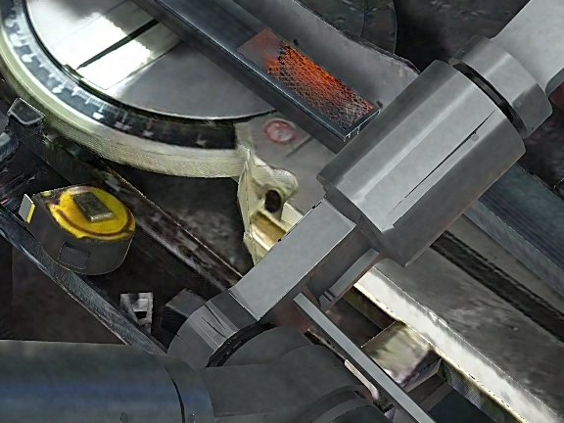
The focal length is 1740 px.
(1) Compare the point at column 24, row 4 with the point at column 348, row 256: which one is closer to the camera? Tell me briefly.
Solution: The point at column 348, row 256, it seems.
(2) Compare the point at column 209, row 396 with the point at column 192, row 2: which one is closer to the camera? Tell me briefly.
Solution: The point at column 209, row 396, it seems.
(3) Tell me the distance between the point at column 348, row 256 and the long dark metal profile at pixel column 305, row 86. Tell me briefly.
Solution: 39 centimetres or so.
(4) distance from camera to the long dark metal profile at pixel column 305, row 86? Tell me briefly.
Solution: It's roughly 133 centimetres from the lens.
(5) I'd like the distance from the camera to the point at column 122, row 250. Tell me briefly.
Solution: Close to 135 centimetres.
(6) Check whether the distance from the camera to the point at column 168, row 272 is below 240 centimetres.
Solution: Yes.
